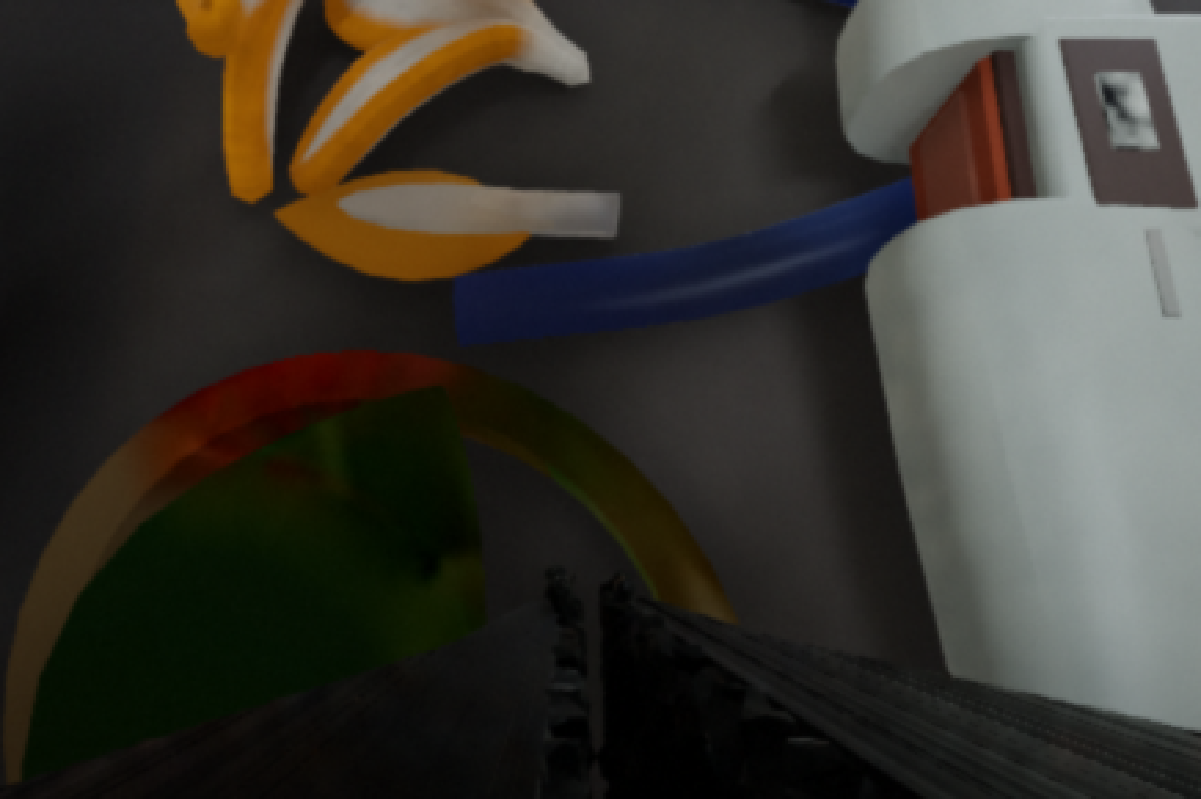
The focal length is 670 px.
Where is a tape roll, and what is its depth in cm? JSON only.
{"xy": [323, 392], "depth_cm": 8.8}
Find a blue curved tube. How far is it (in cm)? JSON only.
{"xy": [778, 246], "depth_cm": 9.5}
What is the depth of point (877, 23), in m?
0.080
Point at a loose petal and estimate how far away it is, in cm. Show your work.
Position in the image: (378, 230)
Opposite edges: (287, 225), (617, 225)
Span in the image = 617 - 287 = 330 px
True span ≈ 5.2 cm
Distance = focal length × true span / span in the image = 670 × 5.2 / 330 = 10.6 cm
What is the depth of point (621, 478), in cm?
8.1
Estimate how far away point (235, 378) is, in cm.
9.0
